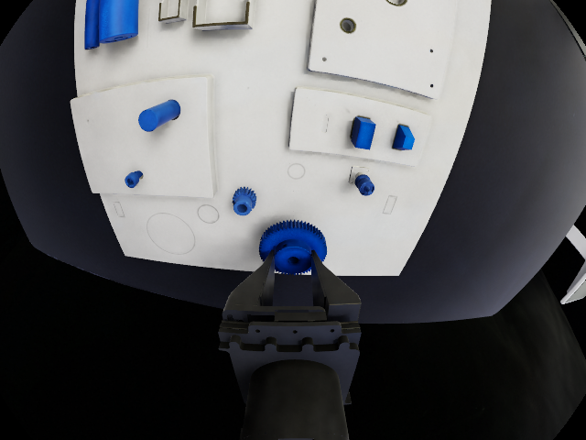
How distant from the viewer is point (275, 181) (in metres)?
0.21

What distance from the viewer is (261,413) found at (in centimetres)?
8.5

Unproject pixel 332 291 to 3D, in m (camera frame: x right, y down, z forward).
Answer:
(0.025, 0.046, 0.143)

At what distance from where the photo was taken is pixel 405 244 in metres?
0.26

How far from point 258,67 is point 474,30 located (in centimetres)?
19.7

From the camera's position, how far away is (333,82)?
0.16 meters

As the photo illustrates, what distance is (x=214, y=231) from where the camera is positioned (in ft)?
0.80

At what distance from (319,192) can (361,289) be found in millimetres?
181

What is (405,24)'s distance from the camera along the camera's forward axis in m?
0.12

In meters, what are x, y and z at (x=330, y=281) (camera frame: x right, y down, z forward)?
(0.025, 0.042, 0.155)

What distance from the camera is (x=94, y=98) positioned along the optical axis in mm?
134

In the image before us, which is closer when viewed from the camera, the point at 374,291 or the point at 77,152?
the point at 77,152

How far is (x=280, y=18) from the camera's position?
126 mm

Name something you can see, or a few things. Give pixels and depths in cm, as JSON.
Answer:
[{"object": "blue peg", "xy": [146, 118], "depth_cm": 12.2}, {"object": "small blue block", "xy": [404, 137], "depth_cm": 16.1}, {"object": "blue grooved cylinder", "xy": [362, 179], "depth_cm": 19.0}, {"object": "small blue gear", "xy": [246, 201], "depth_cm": 20.0}]

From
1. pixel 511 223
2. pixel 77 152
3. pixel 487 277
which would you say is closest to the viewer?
pixel 77 152

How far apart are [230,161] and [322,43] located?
12.3 cm

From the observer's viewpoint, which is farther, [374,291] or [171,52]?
[374,291]

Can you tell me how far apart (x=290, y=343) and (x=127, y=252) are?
269 millimetres
